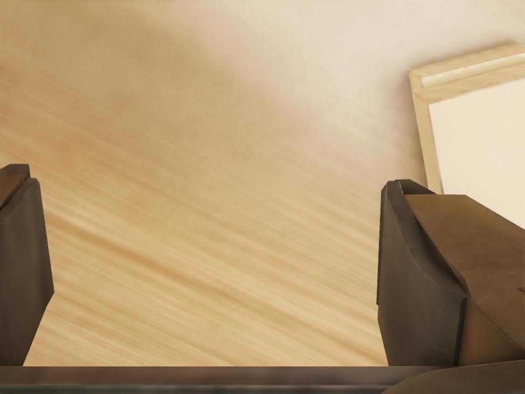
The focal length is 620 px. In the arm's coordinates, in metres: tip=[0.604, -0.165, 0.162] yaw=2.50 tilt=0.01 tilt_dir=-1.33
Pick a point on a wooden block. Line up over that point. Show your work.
Wooden block: pixel (467, 64)
Spot straight below the gripper: (237, 121)
Offset right in the image: about 0.059 m
Offset up in the image: about 0.018 m
Image right, in the arm's axes = (cos(yaw), sin(yaw)) = (cos(2.50), sin(2.50)) = (-0.801, 0.598)
Image up, in the arm's axes = (-sin(yaw), cos(yaw)) = (-0.598, -0.801)
Move = offset right * image right + offset up * image up = 0.059 * (-0.801, 0.598) + 0.018 * (-0.598, -0.801) = (-0.058, 0.021) m
New position = tip + move = (0.604, -0.165) + (-0.058, 0.021) = (0.546, -0.144) m
Length of the move = sqrt((-0.058)^2 + 0.021^2) = 0.062 m
Already lined up (within 0.02 m)? 0.062 >= 0.02, so no
